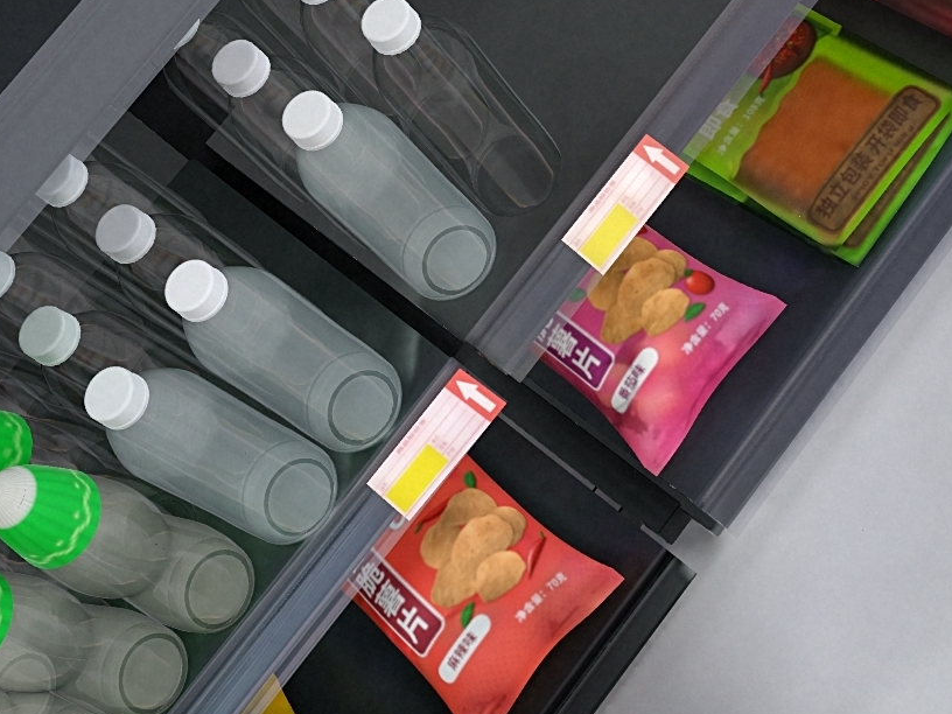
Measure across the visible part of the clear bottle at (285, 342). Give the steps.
Physical size: about 6.6 cm
Opposite edges: (250, 396), (312, 304)
Apparent size = sqrt((312 - 250)^2 + (396 - 304)^2) = 111 px
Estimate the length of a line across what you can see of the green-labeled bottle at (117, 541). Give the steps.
Physical size: about 6.3 cm
Opposite edges: (91, 595), (142, 493)
Apparent size = sqrt((142 - 91)^2 + (595 - 493)^2) = 114 px
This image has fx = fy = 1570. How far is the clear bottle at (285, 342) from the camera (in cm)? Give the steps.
Distance from the camera = focal length * physical size / apparent size = 1570 * 6.6 / 111 = 93.4 cm
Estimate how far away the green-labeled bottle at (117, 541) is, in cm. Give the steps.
Distance from the camera = focal length * physical size / apparent size = 1570 * 6.3 / 114 = 86.8 cm
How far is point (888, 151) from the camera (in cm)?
132.4
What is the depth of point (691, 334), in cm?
129.0
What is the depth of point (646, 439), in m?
1.285
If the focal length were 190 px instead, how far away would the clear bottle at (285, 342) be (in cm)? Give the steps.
Distance from the camera = focal length * physical size / apparent size = 190 * 6.6 / 111 = 11.3 cm
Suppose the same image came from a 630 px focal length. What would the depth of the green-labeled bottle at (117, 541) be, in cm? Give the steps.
Distance from the camera = focal length * physical size / apparent size = 630 * 6.3 / 114 = 34.8 cm
